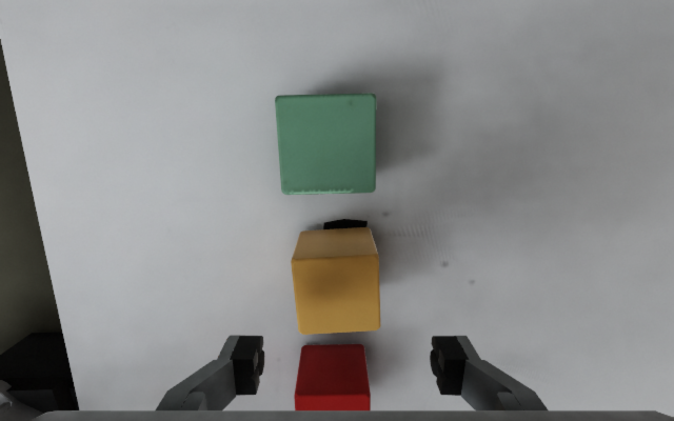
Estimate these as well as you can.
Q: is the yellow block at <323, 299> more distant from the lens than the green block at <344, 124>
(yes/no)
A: yes
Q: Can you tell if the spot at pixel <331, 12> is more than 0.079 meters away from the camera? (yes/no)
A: yes
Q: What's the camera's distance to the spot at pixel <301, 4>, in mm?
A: 180 millimeters
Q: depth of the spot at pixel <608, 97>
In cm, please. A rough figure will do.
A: 19 centimeters
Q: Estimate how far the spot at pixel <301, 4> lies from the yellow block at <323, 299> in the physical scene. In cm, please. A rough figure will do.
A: 16 centimeters
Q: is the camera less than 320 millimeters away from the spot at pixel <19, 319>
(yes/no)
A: no
